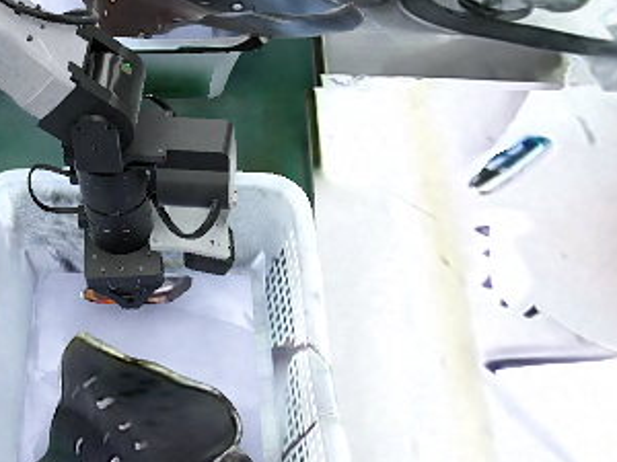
Q: What's the distance to the white basket at (293, 304) from the camera position?
A: 109.6 cm
Q: Can you tell how far the point at (196, 385) is from the camera?
A: 103.9 cm
Q: what's the real distance the white basket at (293, 304) to the point at (157, 142)
A: 22.4 cm
Q: Camera distance of the point at (157, 142)?
A: 94.9 cm
Q: How far from the camera would you say the point at (29, 83) is?
A: 88.1 cm
Q: From this vantage point, how far off is the point at (179, 54)?
A: 126.6 cm
Q: What's the camera depth reading for the point at (163, 208)?
A: 101.4 cm
Q: Can you tell how far the point at (262, 253) is from the camera?
A: 117.3 cm
